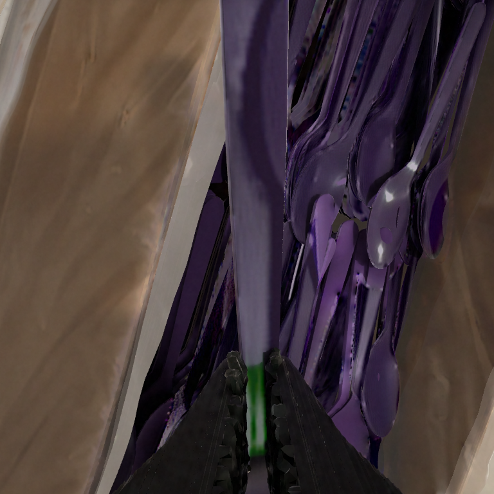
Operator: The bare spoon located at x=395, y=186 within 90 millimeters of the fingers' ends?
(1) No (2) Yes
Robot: 1
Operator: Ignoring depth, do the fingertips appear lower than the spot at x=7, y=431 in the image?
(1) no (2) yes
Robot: 1
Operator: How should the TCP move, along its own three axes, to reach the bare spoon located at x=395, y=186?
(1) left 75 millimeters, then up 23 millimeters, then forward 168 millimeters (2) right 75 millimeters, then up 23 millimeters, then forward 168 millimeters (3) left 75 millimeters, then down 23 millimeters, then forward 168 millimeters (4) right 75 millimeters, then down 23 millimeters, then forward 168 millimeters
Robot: 4
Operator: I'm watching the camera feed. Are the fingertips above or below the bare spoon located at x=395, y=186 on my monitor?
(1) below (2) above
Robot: 1
